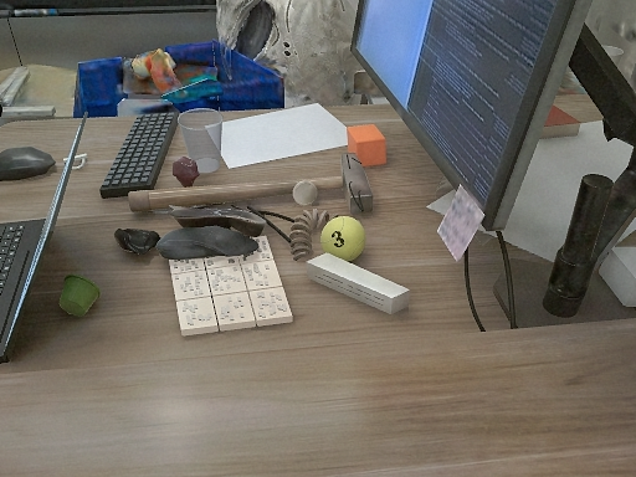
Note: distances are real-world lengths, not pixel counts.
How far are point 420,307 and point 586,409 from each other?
25.5cm

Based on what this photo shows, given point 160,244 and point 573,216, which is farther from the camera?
point 160,244

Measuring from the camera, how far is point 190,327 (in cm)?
78.2

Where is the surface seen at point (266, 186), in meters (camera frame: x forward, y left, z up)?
(1.027, 0.087, 0.087)

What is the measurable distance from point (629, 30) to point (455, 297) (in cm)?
107.2

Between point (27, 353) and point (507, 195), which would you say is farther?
point (27, 353)

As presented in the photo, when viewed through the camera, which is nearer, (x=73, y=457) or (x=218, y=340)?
(x=73, y=457)

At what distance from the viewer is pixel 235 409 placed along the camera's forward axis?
0.634m

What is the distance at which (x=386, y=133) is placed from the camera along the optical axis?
1264mm

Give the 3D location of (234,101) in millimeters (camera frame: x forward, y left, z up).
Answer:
(1809, 250, 409)

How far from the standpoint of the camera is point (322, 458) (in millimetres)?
586

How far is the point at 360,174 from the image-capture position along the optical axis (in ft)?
3.454

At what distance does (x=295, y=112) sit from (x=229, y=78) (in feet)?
1.704

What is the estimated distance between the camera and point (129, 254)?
92.9 cm

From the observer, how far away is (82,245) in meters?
0.947

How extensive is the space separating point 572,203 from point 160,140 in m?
0.767

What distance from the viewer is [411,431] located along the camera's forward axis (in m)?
0.611
